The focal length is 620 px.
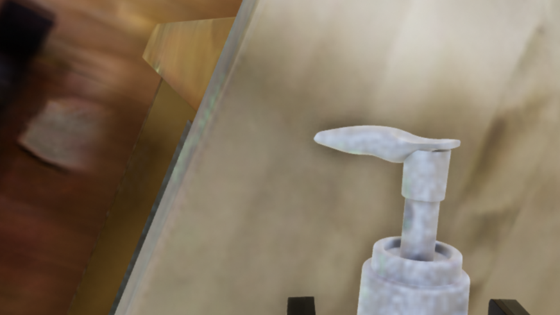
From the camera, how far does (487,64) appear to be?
20.5 cm

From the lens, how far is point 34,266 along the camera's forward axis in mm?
1060

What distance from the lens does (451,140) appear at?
0.160m

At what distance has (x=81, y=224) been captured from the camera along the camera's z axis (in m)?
1.067

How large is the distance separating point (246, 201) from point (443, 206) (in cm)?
7.0

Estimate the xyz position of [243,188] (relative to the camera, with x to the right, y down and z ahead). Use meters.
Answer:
(-0.011, 0.010, 0.192)

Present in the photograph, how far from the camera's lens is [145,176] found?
817 millimetres

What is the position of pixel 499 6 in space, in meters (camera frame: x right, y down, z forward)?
(0.072, -0.050, 0.202)

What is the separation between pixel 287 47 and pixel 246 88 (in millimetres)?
18

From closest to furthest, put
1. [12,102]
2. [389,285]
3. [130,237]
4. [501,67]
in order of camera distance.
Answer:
1. [389,285]
2. [501,67]
3. [130,237]
4. [12,102]

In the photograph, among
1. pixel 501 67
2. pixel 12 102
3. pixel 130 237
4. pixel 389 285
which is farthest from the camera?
pixel 12 102

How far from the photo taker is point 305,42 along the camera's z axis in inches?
7.40

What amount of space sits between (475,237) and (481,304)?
26mm

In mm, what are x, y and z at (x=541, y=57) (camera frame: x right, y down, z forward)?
(89, -34, 210)

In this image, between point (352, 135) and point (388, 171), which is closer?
point (352, 135)

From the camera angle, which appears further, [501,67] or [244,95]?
[501,67]

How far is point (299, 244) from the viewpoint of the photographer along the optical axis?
20.1cm

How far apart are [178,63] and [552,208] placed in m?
0.367

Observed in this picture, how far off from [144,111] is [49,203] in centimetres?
22.1

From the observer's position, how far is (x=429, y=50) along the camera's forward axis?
199 millimetres

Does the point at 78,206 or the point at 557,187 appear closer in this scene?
the point at 557,187

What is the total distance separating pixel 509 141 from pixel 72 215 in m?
0.957

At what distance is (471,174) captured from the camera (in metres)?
0.212
